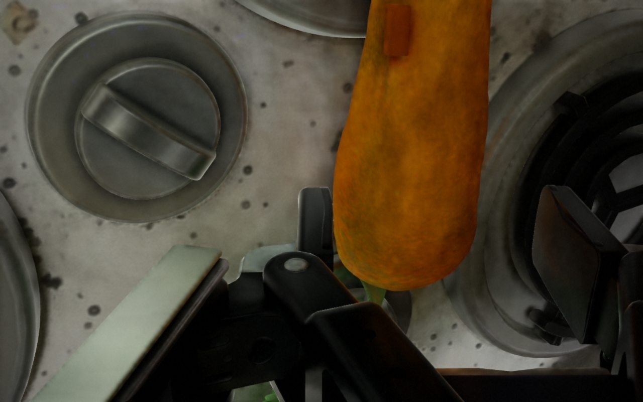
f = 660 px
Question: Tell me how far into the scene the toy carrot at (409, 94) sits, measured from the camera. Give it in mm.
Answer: 148

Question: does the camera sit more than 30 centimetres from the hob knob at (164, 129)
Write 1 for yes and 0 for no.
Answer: 0

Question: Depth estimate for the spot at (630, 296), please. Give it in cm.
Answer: 11.2

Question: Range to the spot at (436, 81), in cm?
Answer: 14.5

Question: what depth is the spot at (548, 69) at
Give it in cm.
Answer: 20.4

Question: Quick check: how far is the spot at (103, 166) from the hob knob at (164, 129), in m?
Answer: 0.018

